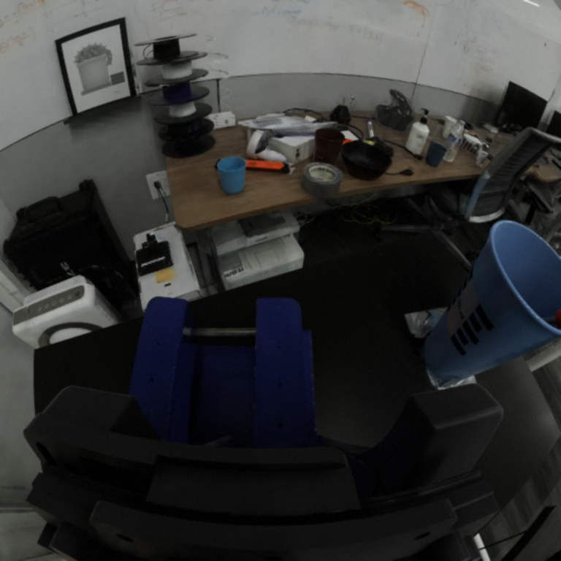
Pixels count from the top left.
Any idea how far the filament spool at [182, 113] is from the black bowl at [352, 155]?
I'd say 58 centimetres.
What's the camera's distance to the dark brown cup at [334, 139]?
The depth is 80 centimetres.
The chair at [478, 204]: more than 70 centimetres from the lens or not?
Yes.
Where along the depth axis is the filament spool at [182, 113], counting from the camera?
I'd say 76 centimetres.
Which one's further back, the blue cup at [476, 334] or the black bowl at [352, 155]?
I'd go with the black bowl.
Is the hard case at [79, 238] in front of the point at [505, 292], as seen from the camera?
No.
